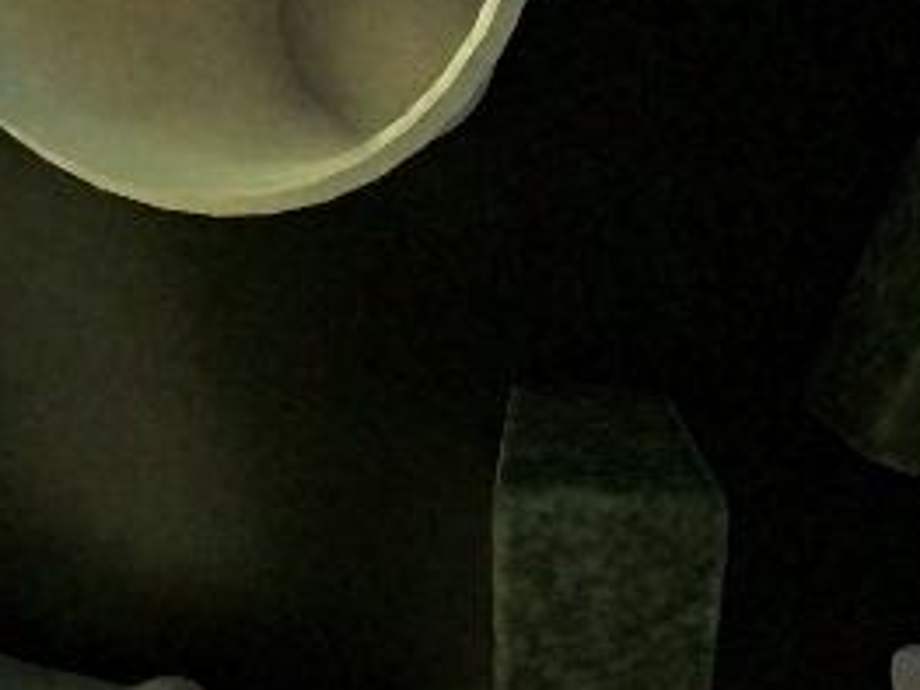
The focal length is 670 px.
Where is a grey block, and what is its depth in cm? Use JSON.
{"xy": [578, 670], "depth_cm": 9.1}
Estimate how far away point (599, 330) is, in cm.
13.2
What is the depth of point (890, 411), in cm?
10.3
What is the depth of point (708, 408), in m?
0.14
